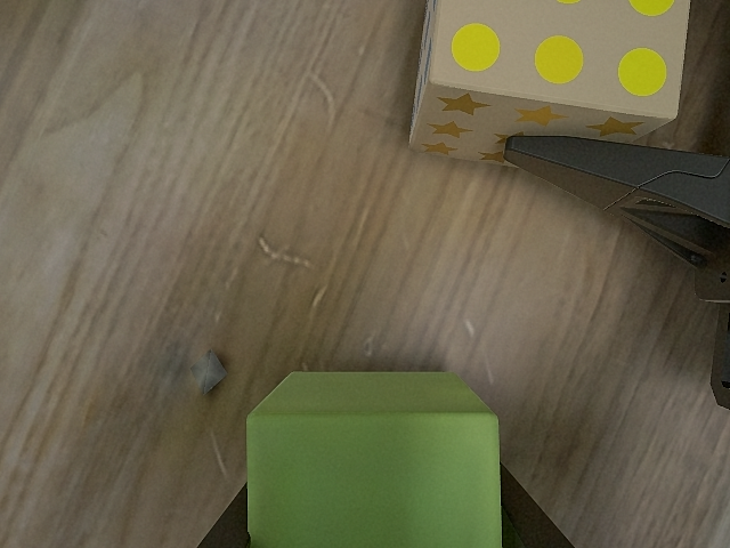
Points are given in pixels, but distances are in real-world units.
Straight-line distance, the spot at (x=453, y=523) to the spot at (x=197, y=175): 13.3 centimeters.
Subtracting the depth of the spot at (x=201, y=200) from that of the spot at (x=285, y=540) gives -6.4 centimeters.
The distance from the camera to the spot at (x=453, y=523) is 9.6 centimeters.
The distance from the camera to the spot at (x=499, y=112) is 11.4 centimeters.
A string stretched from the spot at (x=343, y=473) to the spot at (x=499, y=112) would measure 9.2 centimeters.
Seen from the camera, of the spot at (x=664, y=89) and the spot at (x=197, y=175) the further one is the spot at (x=197, y=175).
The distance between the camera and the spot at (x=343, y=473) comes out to 9.6 centimeters.
